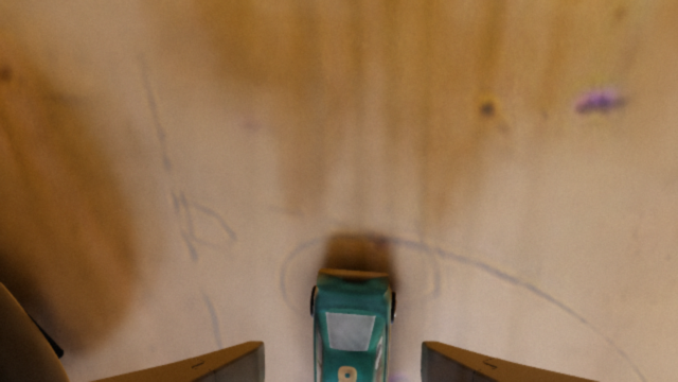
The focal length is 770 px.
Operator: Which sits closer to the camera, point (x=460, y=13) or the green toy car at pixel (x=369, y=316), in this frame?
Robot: point (x=460, y=13)
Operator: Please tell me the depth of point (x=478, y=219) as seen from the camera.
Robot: 8.6 inches
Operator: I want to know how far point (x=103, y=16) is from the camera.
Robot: 7.7 inches
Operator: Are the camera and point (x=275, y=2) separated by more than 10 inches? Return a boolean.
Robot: false
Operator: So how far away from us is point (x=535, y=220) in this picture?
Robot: 8.5 inches
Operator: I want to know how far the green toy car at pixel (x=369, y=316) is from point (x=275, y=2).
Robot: 3.6 inches
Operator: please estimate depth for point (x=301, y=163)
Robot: 8.4 inches
